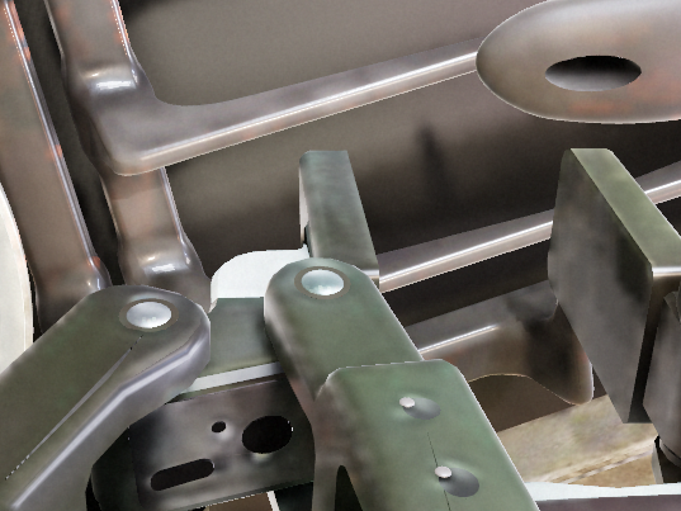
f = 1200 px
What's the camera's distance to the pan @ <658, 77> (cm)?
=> 20.3 cm.
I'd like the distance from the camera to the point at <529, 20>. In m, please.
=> 0.198 m.
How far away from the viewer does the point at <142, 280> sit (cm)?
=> 29.1 cm.
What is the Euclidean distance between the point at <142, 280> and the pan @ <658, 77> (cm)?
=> 13.8 cm.
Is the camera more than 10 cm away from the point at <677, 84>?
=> Yes.
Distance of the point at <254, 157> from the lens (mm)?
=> 320 mm.
